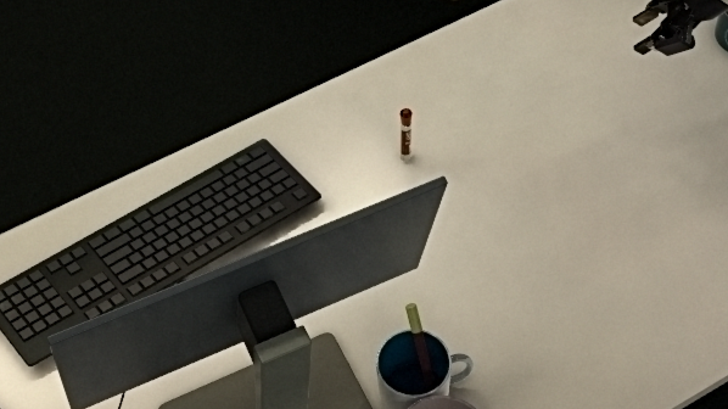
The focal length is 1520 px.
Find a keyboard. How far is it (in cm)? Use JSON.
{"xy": [144, 234], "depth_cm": 227.9}
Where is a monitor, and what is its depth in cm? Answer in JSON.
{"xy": [328, 387], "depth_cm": 213.7}
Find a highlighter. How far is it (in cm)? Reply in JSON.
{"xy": [424, 359], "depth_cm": 209.6}
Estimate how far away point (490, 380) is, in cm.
215.6
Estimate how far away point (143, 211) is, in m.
2.307
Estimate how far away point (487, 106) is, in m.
2.455
